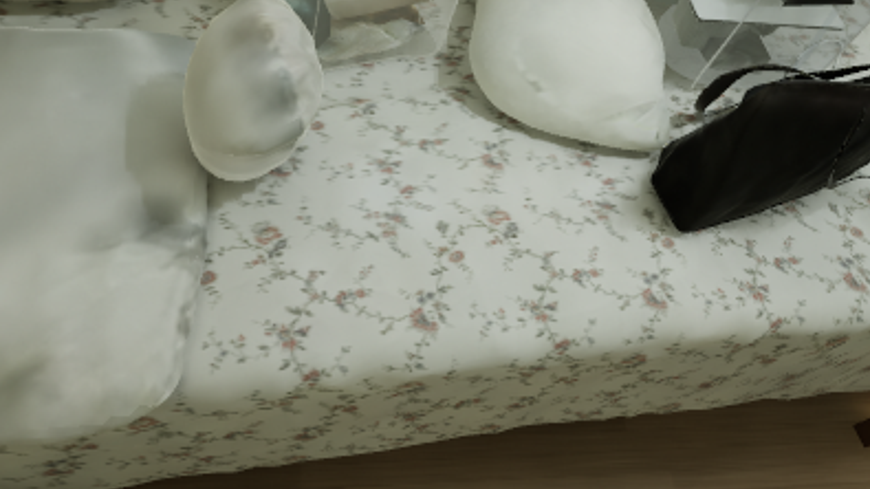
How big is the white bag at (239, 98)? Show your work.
Real span ≈ 20.2 cm
Opposite edges: (191, 147), (308, 30)
Span in the image = √((308 - 191)² + (147 - 30)²) = 165 px
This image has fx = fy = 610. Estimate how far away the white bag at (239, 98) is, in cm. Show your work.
Distance = focal length × real span / span in the image = 610 × 20.2 / 165 = 74.7 cm
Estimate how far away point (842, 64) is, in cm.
132.6
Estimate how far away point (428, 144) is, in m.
0.995
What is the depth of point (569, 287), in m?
0.861
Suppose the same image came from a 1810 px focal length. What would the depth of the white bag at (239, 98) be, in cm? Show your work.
Distance = focal length × real span / span in the image = 1810 × 20.2 / 165 = 221.6 cm
